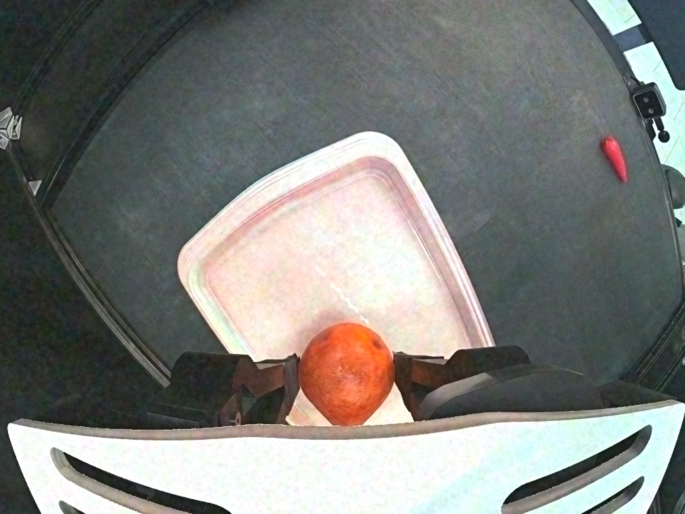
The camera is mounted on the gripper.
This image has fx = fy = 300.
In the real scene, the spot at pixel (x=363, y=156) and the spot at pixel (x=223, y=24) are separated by 9.8 inches, point to point.
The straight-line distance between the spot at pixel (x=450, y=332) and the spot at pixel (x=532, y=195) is 8.0 inches.
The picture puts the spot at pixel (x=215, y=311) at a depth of 6.9 inches.
